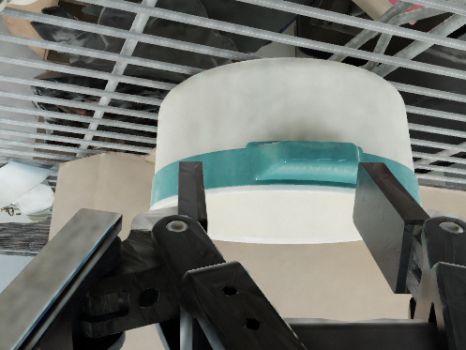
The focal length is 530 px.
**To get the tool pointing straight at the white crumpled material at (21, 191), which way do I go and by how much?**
Left by 152 millimeters, down by 103 millimeters

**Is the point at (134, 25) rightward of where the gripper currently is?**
Nope

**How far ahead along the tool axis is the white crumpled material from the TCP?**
About 199 millimeters

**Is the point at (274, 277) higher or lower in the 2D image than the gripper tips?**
Lower

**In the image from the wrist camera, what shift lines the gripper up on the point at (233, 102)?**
Left by 10 millimeters, up by 13 millimeters

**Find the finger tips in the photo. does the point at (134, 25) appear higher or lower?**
Higher

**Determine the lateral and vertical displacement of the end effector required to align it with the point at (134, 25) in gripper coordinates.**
Left by 50 millimeters, up by 43 millimeters

